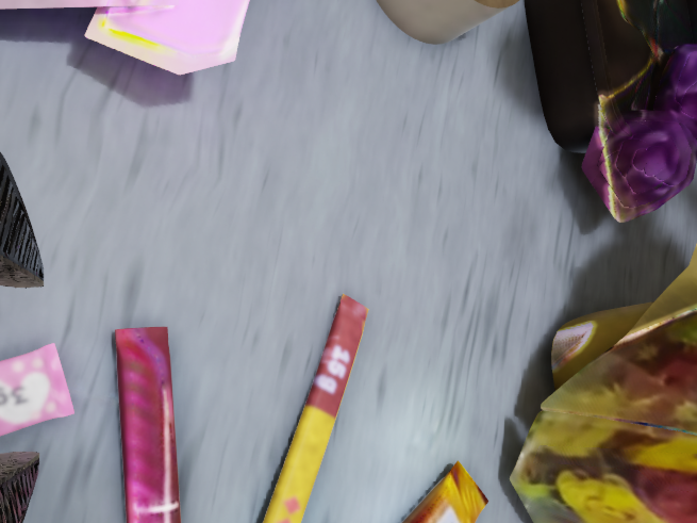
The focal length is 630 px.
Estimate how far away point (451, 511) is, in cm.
33.6
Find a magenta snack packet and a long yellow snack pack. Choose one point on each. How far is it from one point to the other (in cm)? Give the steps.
Magenta snack packet: pixel (145, 348), depth ≈ 26.3 cm
Long yellow snack pack: pixel (300, 456), depth ≈ 29.5 cm
Difference across the image ≈ 8.5 cm
Depth difference = 29.5 - 26.3 = 3.2 cm
Straight-line distance = √(difference across the image² + depth difference²) = √(8.5² + 3.2²) = 9.1 cm
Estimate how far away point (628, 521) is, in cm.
31.9
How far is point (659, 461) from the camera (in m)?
0.302
